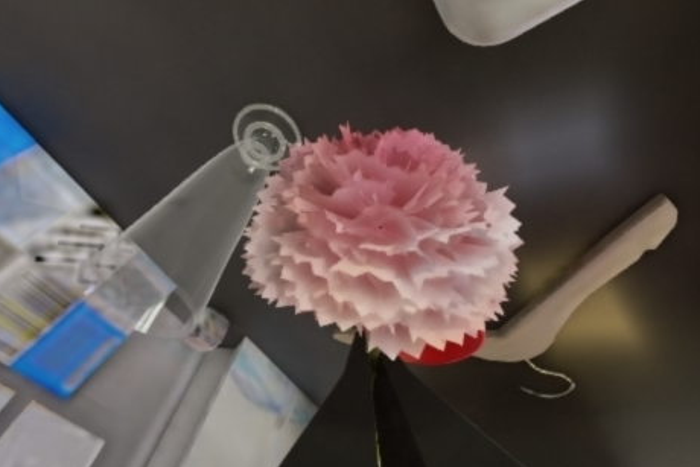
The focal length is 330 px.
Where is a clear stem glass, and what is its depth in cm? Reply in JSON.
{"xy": [195, 225], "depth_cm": 14.1}
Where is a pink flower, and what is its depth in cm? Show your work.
Location: (344, 184)
Edge pixels: (278, 159), (485, 320)
Size in pixels = √((485 - 278)² + (320 - 159)²) = 262 px
Physical size ≈ 5.6 cm
Depth = focal length · physical size / size in pixels = 330 · 5.6 / 262 = 7.1 cm
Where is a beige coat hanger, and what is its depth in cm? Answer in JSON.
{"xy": [550, 311], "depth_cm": 29.3}
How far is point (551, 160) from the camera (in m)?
0.218
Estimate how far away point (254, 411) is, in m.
0.414
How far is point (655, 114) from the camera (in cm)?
19.1
